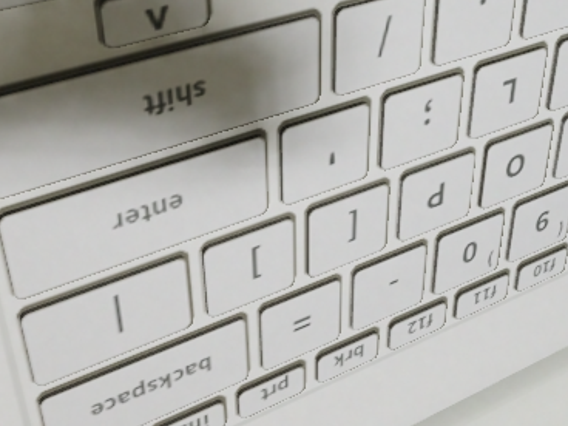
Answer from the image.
<question>Distance of the spot at (348, 159) from the lens? Round it.</question>
<answer>6 in.</answer>
<question>Which one is more in the foreground, the spot at (236, 371) or the spot at (398, 391)?</question>
<answer>The spot at (236, 371).</answer>
<question>Work out how much farther the spot at (269, 301) lies from the camera than the spot at (111, 175) does. Round it.</question>
<answer>1 in.</answer>
<question>what depth is the spot at (471, 0) at
Round it.</question>
<answer>6 in.</answer>
<question>How far is the spot at (547, 408) to the spot at (348, 159)? Round it.</question>
<answer>4 in.</answer>
<question>Work out how far the spot at (398, 391) is from the spot at (471, 0). Round it.</question>
<answer>3 in.</answer>
<question>Depth estimate for the spot at (547, 408), please. Round it.</question>
<answer>8 in.</answer>
